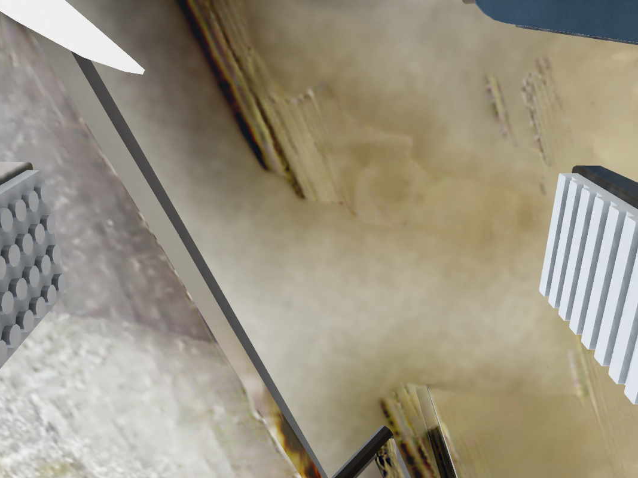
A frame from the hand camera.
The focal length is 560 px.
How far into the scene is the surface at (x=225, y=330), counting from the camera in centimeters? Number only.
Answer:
23
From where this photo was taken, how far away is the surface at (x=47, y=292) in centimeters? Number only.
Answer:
9
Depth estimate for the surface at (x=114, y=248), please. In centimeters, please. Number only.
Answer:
21
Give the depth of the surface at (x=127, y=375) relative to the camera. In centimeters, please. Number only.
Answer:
23
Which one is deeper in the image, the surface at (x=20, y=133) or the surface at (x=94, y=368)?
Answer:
surface at (x=94, y=368)
